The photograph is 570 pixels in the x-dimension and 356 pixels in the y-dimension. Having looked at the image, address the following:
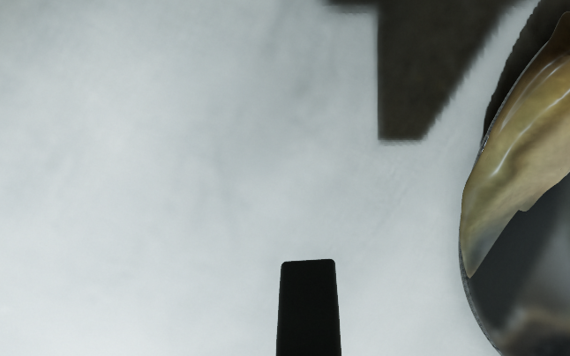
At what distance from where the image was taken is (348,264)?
0.205 metres

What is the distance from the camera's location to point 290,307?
14.5 centimetres

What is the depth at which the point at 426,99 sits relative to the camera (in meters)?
0.195

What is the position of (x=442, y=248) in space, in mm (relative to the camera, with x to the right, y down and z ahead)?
(27, 12, 203)

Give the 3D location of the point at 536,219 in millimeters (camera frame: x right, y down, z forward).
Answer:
(41, 7, 194)

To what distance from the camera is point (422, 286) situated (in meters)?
0.205

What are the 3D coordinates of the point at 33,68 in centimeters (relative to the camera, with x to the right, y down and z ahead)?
(-4.1, -1.8, 19.6)

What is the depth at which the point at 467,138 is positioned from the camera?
0.646 ft

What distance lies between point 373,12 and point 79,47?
0.048m

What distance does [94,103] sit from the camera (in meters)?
0.197

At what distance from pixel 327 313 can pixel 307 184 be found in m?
0.059

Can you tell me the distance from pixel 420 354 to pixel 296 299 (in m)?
0.068

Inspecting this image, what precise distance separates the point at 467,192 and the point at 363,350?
4.1cm

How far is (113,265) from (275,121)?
38mm

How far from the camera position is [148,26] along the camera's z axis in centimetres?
19.3

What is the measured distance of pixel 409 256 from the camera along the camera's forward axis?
0.204 metres

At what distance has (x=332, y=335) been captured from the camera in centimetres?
13.7
